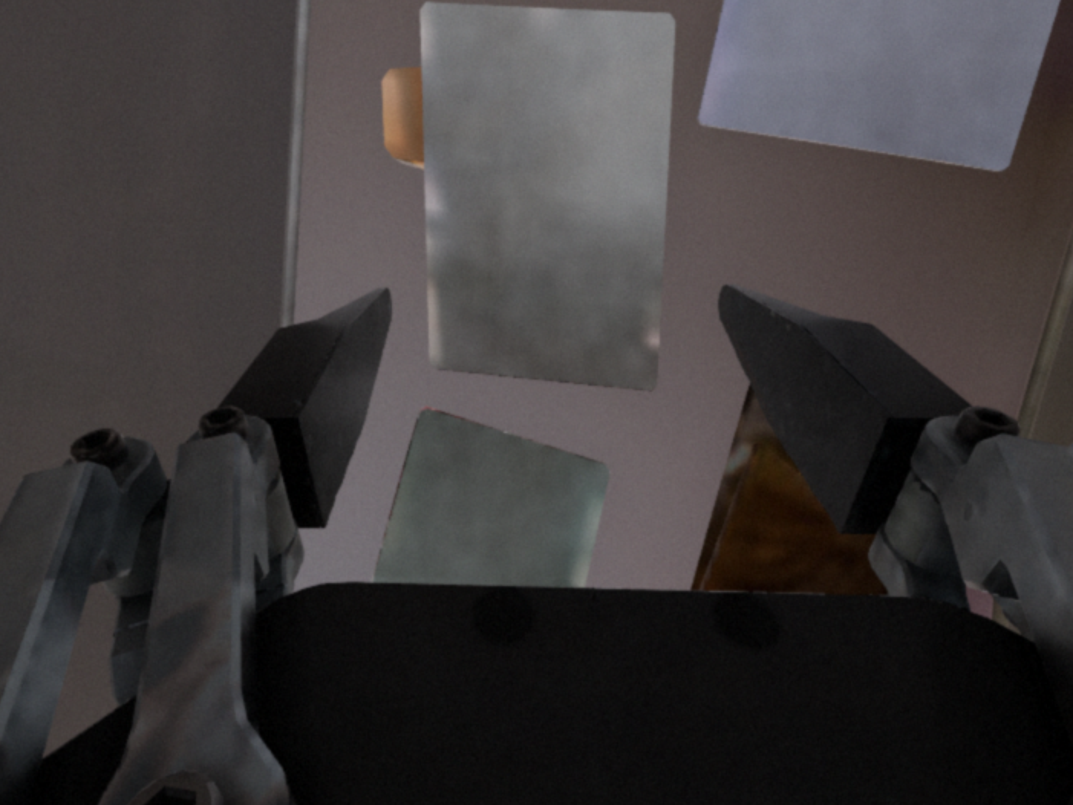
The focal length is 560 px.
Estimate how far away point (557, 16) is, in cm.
13.0
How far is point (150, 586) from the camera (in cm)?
6.8
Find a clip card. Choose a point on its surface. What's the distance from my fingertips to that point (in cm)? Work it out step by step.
Where the fingertips would meet: pixel (553, 288), depth: about 13.2 cm
Clip card: pixel (576, 276), depth: about 14.3 cm
Forward = object depth - fingertip depth = 14.3 - 13.2 = 1.1 cm
Right of the fingertips: about 0.7 cm
Down from the fingertips: about -0.5 cm
Total distance = sqrt(forward^2 + right^2 + down^2) = sqrt(1.1^2 + 0.7^2 + (-0.5)^2) = 1.4 cm
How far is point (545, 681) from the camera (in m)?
0.04
